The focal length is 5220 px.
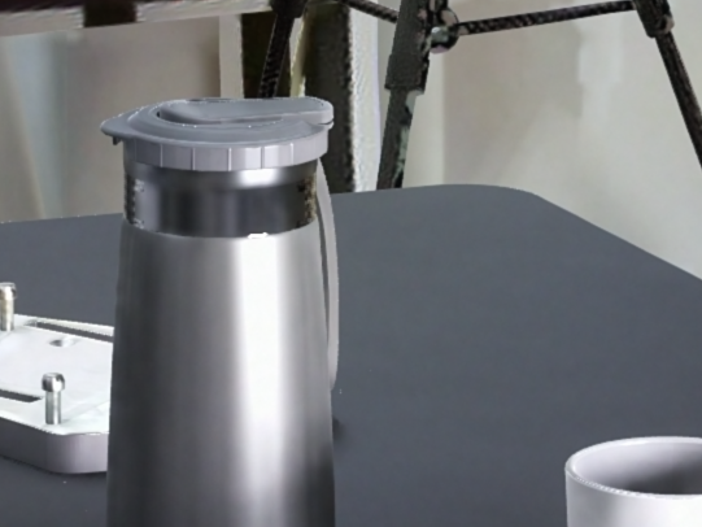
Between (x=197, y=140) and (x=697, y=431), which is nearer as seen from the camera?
(x=197, y=140)

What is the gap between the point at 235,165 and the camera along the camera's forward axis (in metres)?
2.076

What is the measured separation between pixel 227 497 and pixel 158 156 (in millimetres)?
142

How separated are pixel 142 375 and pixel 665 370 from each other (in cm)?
58.3

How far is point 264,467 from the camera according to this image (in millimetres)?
2106

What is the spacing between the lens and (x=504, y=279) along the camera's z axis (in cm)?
281.6

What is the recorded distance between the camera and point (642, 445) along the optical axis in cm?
205.9

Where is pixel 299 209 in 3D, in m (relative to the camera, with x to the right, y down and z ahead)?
(-0.021, -0.022, 2.102)

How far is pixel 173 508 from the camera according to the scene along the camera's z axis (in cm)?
210.9

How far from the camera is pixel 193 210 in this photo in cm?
208.5

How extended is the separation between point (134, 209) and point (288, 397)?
9.8 centimetres

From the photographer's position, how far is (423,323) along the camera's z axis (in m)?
2.724

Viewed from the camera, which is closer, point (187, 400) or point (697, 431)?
point (187, 400)

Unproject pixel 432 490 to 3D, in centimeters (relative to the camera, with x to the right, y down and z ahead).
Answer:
(3.8, 10.5, 242.9)

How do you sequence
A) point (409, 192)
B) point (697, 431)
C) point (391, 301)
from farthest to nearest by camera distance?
point (409, 192) > point (391, 301) > point (697, 431)

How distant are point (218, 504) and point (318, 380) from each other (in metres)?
0.066

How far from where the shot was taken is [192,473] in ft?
6.903
